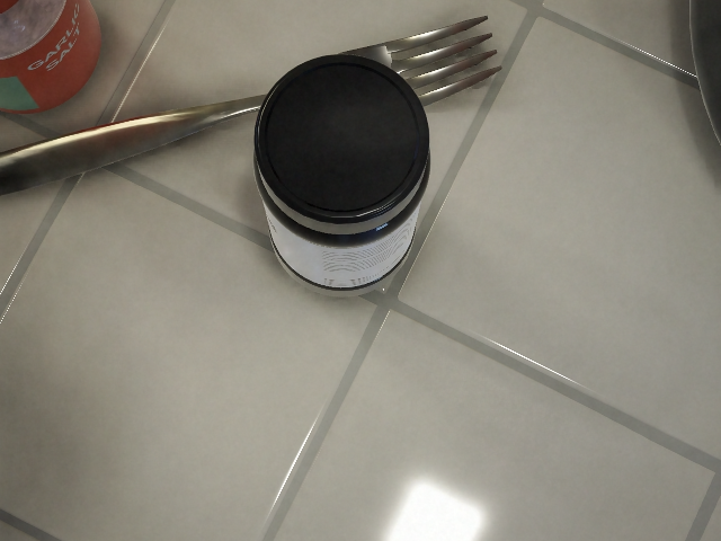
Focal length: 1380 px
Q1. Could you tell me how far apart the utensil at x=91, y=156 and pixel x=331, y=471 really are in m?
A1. Roughly 0.12 metres.

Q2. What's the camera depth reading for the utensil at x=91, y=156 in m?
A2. 0.43 metres, roughly.

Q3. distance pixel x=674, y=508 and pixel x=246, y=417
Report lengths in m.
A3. Straight line: 0.13 metres.

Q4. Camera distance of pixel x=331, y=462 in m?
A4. It's 0.42 metres away.

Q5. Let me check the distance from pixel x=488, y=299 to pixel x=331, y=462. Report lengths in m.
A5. Looks like 0.07 metres.

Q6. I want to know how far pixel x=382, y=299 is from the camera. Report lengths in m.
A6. Roughly 0.43 metres from the viewpoint.

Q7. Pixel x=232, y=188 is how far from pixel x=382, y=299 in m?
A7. That's roughly 0.06 metres.

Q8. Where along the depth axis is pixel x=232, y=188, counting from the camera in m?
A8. It's 0.43 metres away.

